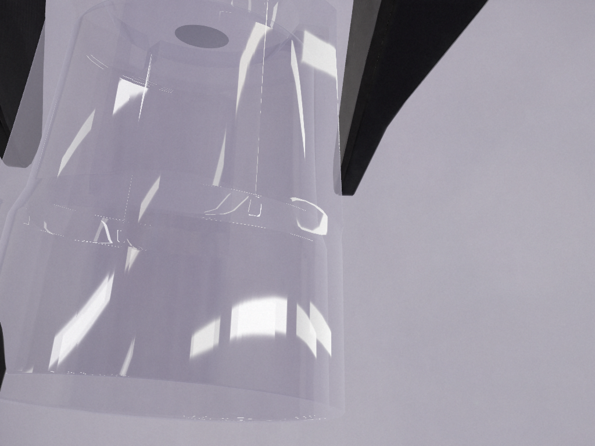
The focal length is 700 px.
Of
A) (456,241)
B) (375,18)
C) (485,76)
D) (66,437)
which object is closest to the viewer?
(375,18)

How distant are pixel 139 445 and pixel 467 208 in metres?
0.30

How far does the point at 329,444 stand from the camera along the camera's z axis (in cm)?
49.9

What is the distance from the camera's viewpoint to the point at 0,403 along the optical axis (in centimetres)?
50.7

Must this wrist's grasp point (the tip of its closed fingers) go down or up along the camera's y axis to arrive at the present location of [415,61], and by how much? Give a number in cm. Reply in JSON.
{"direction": "up", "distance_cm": 5.3}

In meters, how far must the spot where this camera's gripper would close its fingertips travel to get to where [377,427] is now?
0.42

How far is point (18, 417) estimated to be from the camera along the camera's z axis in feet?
1.65

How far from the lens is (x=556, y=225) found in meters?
0.54

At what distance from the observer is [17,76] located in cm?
15.5

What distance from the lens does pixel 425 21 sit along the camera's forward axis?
126mm

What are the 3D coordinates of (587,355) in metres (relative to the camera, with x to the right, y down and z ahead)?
(0.213, 0.098, 0.514)

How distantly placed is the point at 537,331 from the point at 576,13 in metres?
0.27

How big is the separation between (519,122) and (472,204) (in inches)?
3.15

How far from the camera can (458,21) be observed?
4.94 inches

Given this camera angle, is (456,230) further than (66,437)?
Yes

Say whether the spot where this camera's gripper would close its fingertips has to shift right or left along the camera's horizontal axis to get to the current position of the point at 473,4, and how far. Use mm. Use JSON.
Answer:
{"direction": "right", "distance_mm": 27}

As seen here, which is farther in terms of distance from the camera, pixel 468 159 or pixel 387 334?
pixel 468 159

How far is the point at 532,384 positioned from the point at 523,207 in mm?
135

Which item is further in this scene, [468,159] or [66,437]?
[468,159]

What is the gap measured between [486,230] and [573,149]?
0.327 feet

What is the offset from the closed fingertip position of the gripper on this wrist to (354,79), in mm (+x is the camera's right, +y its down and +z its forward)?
(8, -53, 49)

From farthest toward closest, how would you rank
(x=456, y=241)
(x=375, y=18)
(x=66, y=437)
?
(x=456, y=241) > (x=66, y=437) > (x=375, y=18)

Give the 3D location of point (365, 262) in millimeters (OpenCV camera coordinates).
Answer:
(52, 30, 533)

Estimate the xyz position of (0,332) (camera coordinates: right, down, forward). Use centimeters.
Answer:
(-4.1, 1.5, 9.6)

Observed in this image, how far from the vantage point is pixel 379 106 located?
0.14 meters

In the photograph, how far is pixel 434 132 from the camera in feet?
1.83

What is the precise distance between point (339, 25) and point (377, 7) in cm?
47.6
